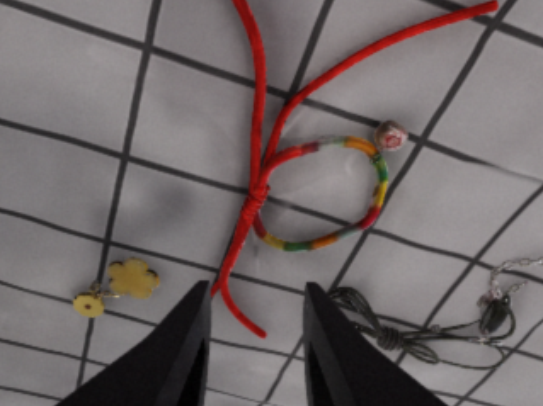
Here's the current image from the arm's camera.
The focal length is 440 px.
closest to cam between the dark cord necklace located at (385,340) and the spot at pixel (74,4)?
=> The spot at pixel (74,4)
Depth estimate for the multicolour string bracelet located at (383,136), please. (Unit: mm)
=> 145 millimeters
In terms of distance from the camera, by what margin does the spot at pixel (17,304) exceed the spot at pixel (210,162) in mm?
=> 33 millimeters
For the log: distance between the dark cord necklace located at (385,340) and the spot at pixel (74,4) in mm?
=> 169 millimeters
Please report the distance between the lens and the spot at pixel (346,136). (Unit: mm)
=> 147 millimeters
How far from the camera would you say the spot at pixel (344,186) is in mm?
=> 159 millimeters
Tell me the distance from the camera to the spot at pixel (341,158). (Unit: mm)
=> 155 millimeters
